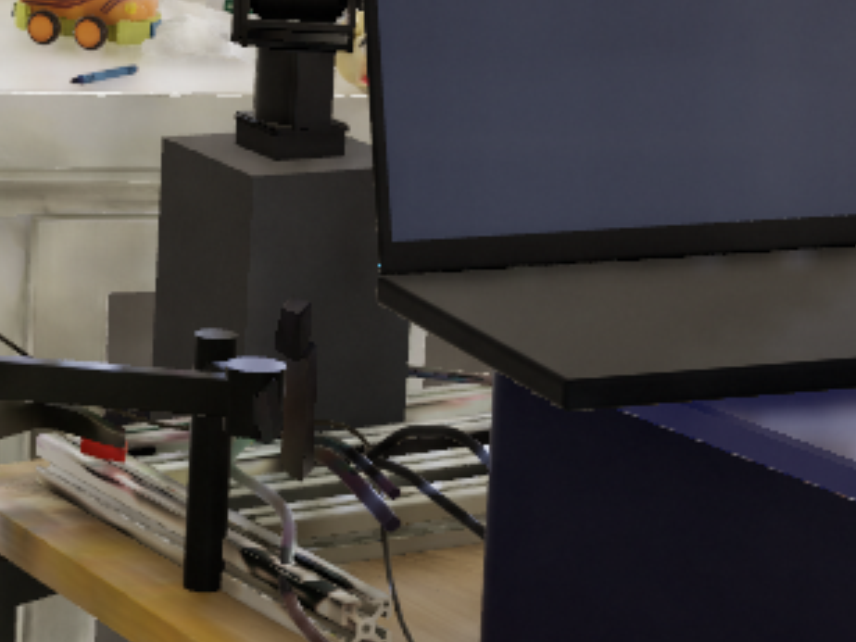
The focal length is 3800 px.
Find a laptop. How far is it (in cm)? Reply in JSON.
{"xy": [710, 54], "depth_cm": 245.8}
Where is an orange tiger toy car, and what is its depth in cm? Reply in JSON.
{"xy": [132, 12], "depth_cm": 314.8}
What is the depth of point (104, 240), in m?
3.019
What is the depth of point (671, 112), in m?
2.444
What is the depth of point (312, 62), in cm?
277.4
